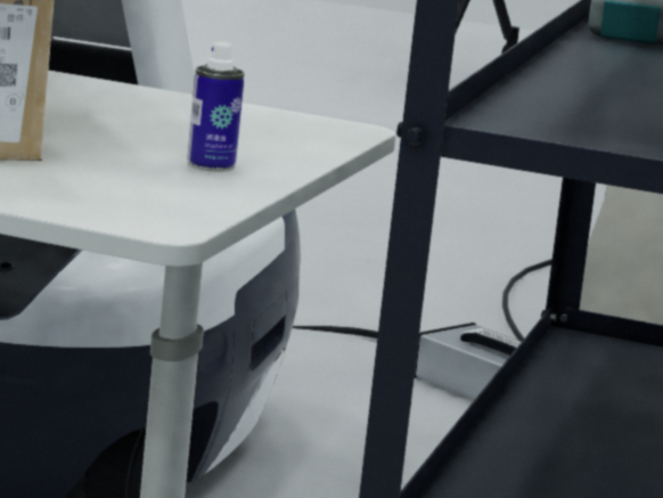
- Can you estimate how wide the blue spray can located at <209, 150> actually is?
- 0.05 m
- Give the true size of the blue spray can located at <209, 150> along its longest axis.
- 0.09 m
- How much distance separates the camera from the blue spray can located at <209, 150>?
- 2.31 m
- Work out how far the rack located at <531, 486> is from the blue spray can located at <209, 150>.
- 0.42 m
